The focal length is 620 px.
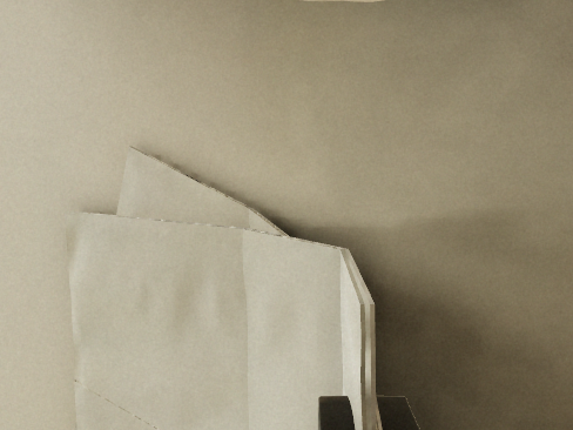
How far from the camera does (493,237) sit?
0.10 meters

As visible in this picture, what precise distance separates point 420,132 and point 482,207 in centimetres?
1.7

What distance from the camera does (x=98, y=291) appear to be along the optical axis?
156mm

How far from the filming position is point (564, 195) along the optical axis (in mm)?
94

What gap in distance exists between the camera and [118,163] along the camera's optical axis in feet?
0.50

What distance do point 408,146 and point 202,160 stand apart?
0.05 meters

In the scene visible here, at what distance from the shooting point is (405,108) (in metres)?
0.11

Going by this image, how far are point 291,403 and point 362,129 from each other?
2.09 inches

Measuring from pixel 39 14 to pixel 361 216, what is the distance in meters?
0.11

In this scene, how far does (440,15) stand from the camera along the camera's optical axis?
102 millimetres

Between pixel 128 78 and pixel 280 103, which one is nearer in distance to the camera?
pixel 280 103

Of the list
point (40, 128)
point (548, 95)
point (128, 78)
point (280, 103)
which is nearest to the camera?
point (548, 95)

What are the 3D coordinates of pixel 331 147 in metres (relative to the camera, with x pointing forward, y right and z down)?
(0.117, 0.009, -0.013)

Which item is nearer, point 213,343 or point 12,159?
point 213,343

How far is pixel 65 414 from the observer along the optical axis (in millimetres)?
178

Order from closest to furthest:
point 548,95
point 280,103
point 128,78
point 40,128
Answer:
point 548,95, point 280,103, point 128,78, point 40,128

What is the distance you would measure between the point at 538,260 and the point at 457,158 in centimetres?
2.1

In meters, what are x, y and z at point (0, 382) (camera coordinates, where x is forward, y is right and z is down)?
(0.196, -0.090, 0.052)

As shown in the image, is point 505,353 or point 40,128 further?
point 40,128

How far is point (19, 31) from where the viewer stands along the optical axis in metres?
0.17

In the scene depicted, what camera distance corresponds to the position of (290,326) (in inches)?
4.59

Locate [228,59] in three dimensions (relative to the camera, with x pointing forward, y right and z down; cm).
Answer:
(12.9, -1.2, -3.3)
